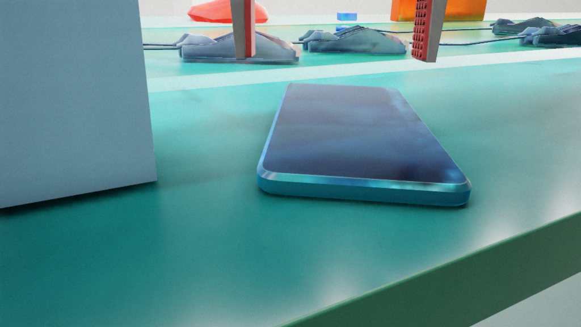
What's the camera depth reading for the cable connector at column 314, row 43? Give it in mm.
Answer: Roughly 553mm.
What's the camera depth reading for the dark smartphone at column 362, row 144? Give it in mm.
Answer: Roughly 197mm.
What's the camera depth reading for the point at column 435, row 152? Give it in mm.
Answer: Roughly 189mm.
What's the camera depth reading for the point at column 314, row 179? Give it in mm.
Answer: Roughly 163mm.
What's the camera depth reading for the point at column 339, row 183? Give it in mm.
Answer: Roughly 162mm.
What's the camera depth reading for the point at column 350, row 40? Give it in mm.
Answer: Roughly 552mm.
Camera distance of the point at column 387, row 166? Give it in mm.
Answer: Roughly 173mm.
